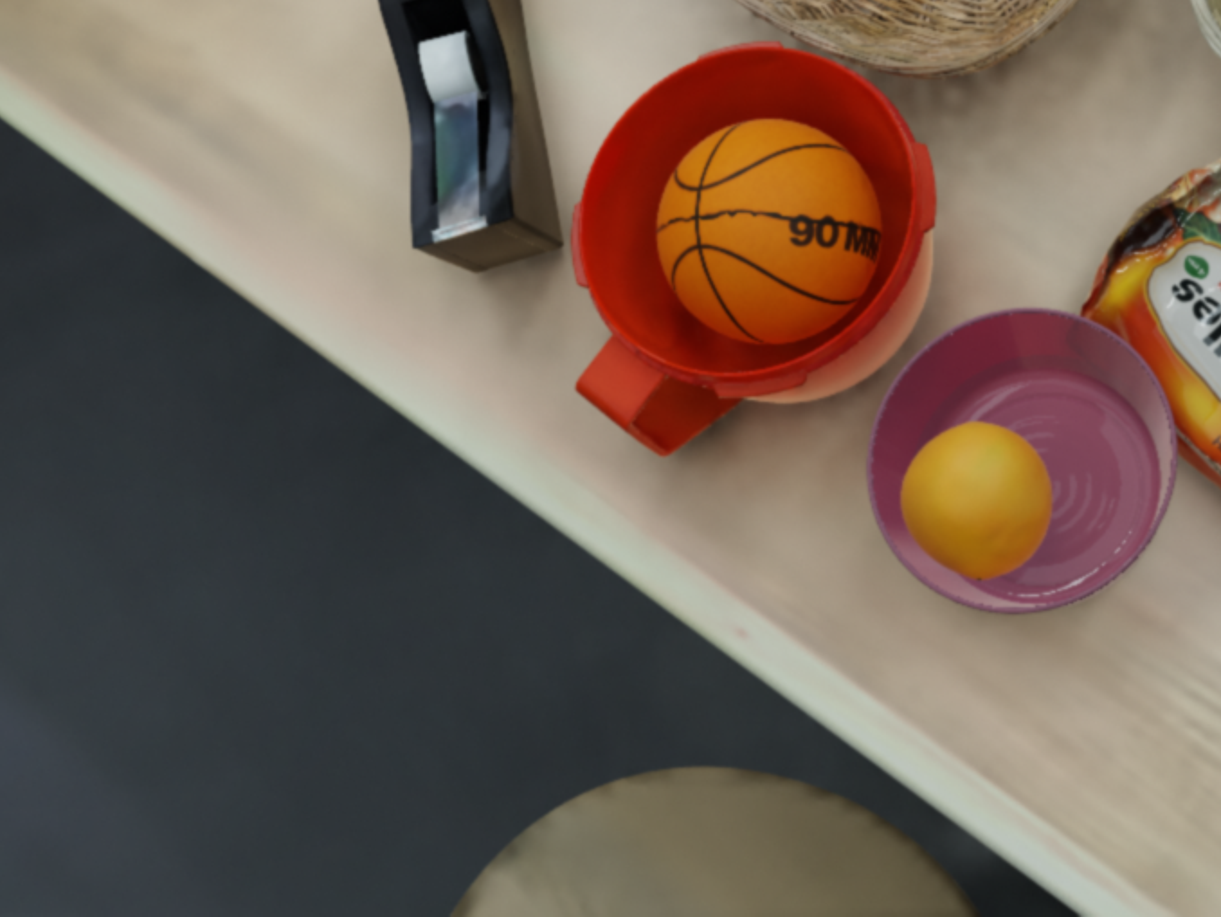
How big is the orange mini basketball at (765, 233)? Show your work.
True size ≈ 8.8 cm
Edges: (689, 310), (848, 152)
Size in pixels = √((848 - 689)² + (310 - 152)²) = 224 px
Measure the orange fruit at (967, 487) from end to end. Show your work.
True size ≈ 5.8 cm
Edges: (924, 445), (1033, 553)
Size in pixels = √((1033 - 924)² + (553 - 445)²) = 153 px
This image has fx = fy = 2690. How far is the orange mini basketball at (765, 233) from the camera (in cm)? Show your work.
Distance from the camera = focal length × true size / size in pixels = 2690 × 8.8 / 224 = 105.7 cm
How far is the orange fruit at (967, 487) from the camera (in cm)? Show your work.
Distance from the camera = focal length × true size / size in pixels = 2690 × 5.8 / 153 = 102.0 cm
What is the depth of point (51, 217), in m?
2.470
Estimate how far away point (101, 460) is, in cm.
236.0
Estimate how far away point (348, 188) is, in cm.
118.7
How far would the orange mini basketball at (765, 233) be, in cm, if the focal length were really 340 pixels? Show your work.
Distance from the camera = focal length × true size / size in pixels = 340 × 8.8 / 224 = 13.4 cm
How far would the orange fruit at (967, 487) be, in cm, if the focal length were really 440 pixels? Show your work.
Distance from the camera = focal length × true size / size in pixels = 440 × 5.8 / 153 = 16.7 cm
